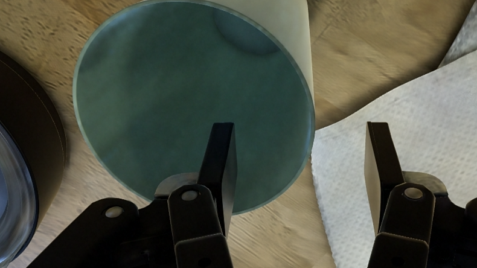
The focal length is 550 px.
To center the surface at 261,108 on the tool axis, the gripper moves 1.9 cm to the left and 2.6 cm down.
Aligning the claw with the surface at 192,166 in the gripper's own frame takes 4.6 cm to the left and 3.2 cm down.
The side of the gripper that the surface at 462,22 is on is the right.
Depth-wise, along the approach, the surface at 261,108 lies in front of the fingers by 7.5 cm.
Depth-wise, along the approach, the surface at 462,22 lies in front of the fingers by 12.2 cm.
